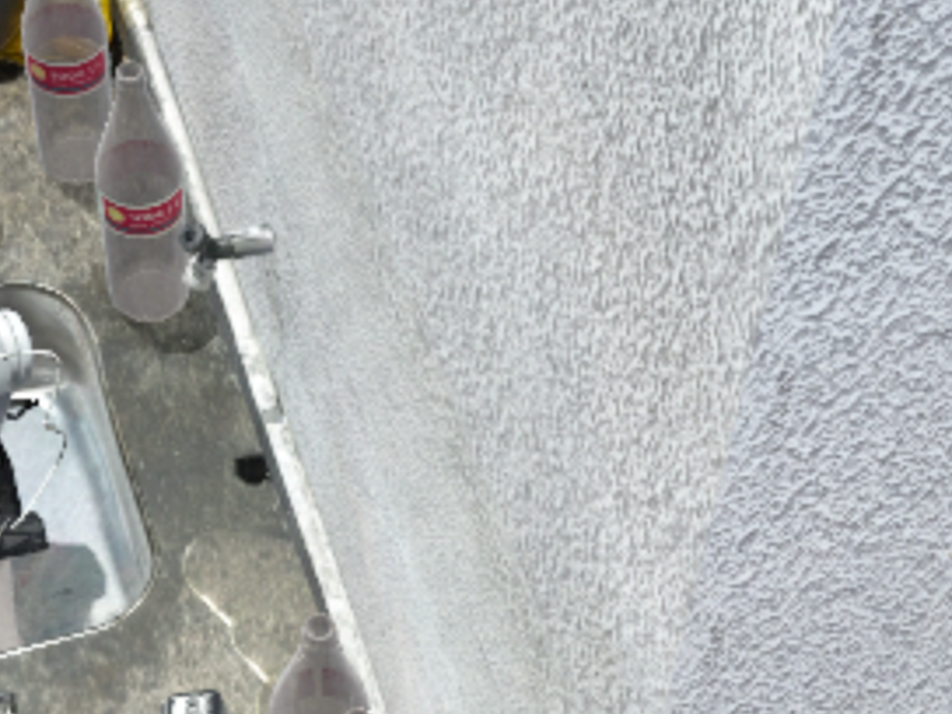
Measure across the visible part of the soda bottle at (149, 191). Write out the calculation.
Real size: about 8.1 cm
Endpoints: (98, 194), (184, 190)
Apparent size = sqrt((184 - 98)^2 + (194 - 190)^2) = 86 px
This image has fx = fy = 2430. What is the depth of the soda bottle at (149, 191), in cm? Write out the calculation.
Depth = focal length * real size / apparent size = 2430 * 8.1 / 86 = 228.9 cm
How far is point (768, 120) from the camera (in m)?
0.97
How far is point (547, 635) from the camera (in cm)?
153.0
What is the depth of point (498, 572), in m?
1.58
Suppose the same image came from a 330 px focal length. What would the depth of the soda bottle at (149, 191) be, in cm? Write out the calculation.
Depth = focal length * real size / apparent size = 330 * 8.1 / 86 = 31.1 cm
